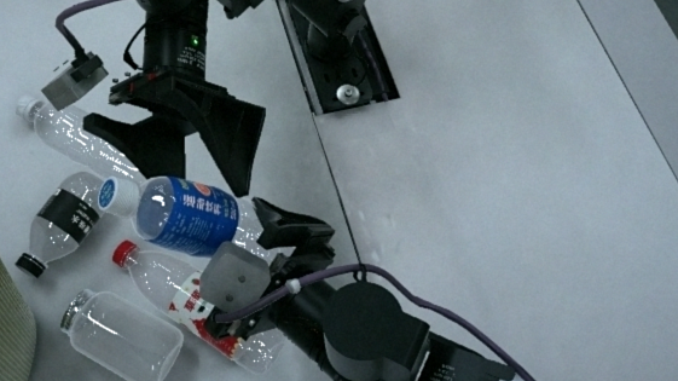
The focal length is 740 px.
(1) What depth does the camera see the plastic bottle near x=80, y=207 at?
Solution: approx. 0.849 meters
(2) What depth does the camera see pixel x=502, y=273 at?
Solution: approx. 0.951 meters
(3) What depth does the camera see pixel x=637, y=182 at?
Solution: approx. 1.036 meters
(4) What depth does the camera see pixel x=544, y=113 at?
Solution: approx. 1.063 meters
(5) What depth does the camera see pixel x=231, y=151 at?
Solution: approx. 0.626 meters
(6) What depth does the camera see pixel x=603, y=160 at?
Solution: approx. 1.043 meters
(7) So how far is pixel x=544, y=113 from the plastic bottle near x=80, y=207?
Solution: approx. 0.646 meters
